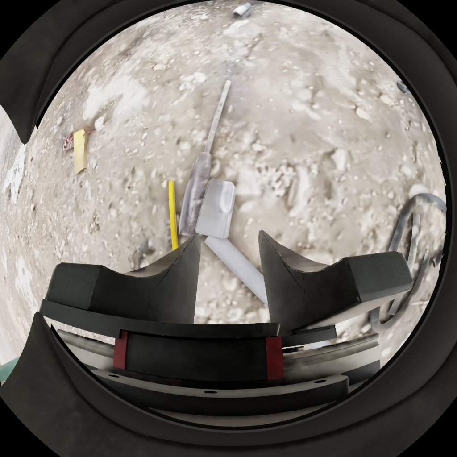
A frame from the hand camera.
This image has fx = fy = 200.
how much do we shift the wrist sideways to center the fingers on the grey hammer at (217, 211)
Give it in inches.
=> Left 0.5 inches
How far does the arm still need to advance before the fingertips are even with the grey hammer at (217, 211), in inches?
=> About 2.6 inches
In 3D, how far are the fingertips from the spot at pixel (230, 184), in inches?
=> About 3.8 inches
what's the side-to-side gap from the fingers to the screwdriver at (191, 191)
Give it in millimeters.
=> Left 44 millimeters
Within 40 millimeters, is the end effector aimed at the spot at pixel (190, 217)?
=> No
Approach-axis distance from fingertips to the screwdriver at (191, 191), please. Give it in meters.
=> About 0.093 meters
